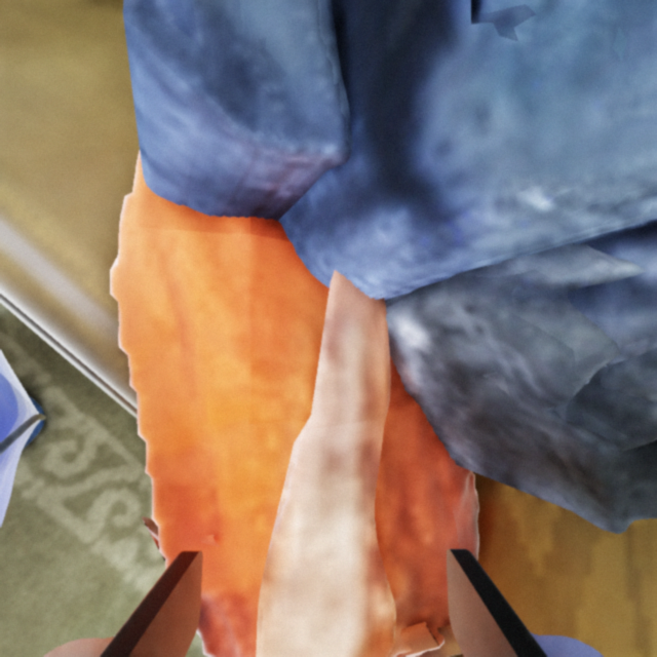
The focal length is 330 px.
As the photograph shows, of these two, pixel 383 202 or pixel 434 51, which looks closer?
pixel 434 51

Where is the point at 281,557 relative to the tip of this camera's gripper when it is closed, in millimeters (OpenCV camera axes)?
(-18, 17, 29)

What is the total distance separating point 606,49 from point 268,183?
0.103m

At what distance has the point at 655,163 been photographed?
65mm

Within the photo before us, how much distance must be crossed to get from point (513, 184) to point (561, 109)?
0.018 meters

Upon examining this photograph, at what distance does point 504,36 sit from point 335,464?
144 mm

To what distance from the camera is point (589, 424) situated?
0.113m

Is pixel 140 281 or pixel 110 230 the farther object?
pixel 110 230

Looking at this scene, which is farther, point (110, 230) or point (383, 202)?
point (110, 230)

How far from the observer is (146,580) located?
0.488m

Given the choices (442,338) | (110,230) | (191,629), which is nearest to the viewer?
(191,629)

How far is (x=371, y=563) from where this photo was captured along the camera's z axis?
0.146 meters

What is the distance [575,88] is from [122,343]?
176mm

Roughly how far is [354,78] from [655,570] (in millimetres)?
255

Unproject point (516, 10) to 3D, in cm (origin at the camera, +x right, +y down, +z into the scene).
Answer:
(3.9, -6.5, 6.7)

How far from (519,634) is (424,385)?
0.122m

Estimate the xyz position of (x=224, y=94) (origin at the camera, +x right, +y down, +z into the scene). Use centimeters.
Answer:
(-2.9, -6.5, 9.1)

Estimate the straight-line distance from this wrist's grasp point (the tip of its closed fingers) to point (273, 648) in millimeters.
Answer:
60

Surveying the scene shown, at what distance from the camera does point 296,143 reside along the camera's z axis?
0.343 feet

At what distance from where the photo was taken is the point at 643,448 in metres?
0.113

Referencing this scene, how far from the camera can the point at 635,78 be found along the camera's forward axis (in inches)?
2.38

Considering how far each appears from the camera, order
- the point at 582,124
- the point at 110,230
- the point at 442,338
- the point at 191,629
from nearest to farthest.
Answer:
the point at 582,124 → the point at 191,629 → the point at 442,338 → the point at 110,230

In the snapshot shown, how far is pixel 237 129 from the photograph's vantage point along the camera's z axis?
98mm

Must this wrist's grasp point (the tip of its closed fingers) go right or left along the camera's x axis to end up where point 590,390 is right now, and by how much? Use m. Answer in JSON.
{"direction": "right", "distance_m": 0.091}

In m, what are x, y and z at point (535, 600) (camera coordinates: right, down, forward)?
(0.116, 0.152, 0.183)

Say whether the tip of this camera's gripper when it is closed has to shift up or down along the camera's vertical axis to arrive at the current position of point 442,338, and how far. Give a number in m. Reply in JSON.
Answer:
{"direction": "up", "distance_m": 0.070}

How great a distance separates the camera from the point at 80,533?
0.462 meters
